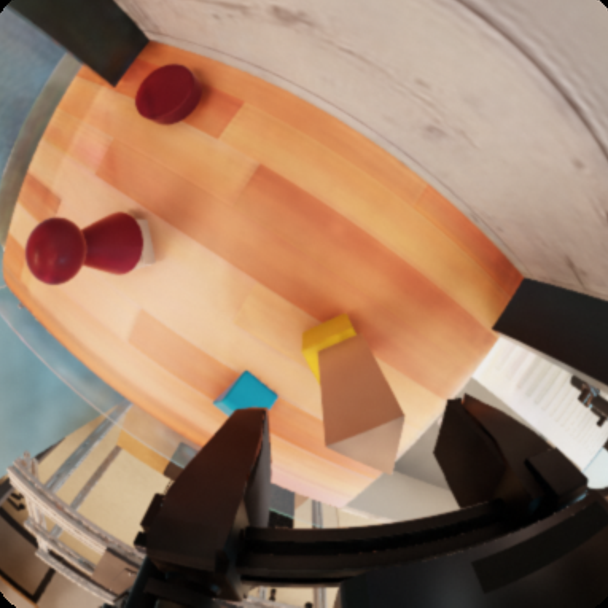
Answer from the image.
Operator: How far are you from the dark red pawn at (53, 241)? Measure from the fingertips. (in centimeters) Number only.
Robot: 13.6
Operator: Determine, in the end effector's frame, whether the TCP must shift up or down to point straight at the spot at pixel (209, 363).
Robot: down
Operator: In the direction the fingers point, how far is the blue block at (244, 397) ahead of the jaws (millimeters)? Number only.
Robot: 86
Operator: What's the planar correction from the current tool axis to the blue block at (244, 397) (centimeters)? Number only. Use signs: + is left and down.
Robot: [5.6, 4.2]
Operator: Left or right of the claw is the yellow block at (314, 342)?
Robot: left
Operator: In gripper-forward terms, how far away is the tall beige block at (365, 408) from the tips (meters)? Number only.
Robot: 0.006
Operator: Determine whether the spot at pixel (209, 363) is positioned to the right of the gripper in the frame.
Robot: No.
